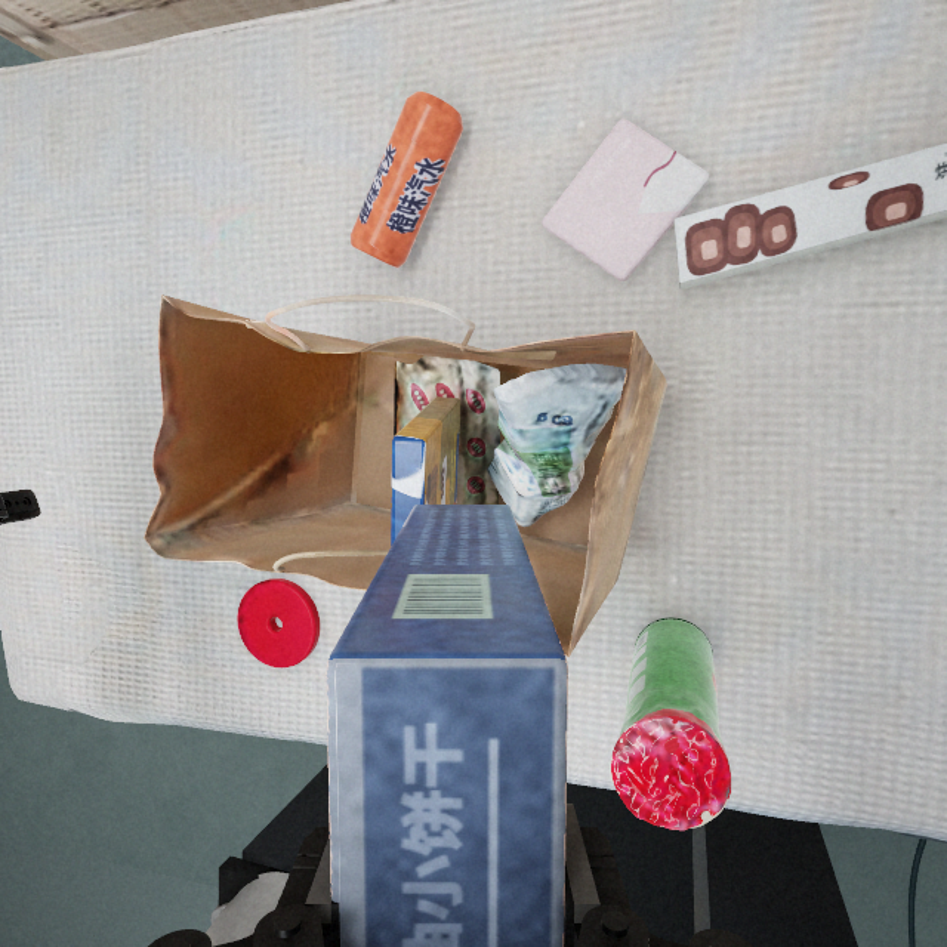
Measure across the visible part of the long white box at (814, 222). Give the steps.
True size: about 5.4 cm
Endpoints: (803, 182), (822, 251)
Apparent size = sqrt((822 - 803)^2 + (251 - 182)^2) = 72 px
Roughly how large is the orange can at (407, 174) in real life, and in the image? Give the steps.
True size: about 13.9 cm
Endpoints: (372, 256), (441, 99)
Apparent size = sqrt((441 - 372)^2 + (256 - 99)^2) = 171 px
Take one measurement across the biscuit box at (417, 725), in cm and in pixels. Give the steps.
True size: about 4.5 cm
Endpoints: (327, 725), (567, 725)
Apparent size = 567 - 327 = 240 px
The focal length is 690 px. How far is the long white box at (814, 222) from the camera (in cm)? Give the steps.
Distance from the camera = focal length * true size / apparent size = 690 * 5.4 / 72 = 51.8 cm
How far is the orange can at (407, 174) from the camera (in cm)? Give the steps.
Distance from the camera = focal length * true size / apparent size = 690 * 13.9 / 171 = 56.1 cm
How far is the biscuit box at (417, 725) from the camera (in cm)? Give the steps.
Distance from the camera = focal length * true size / apparent size = 690 * 4.5 / 240 = 12.9 cm
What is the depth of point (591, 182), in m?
0.578
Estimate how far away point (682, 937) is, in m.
1.222
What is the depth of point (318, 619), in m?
0.708
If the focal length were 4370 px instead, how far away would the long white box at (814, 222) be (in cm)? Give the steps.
Distance from the camera = focal length * true size / apparent size = 4370 * 5.4 / 72 = 327.8 cm
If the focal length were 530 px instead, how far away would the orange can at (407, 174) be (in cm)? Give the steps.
Distance from the camera = focal length * true size / apparent size = 530 * 13.9 / 171 = 43.1 cm
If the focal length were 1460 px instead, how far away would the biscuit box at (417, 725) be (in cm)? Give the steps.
Distance from the camera = focal length * true size / apparent size = 1460 * 4.5 / 240 = 27.4 cm
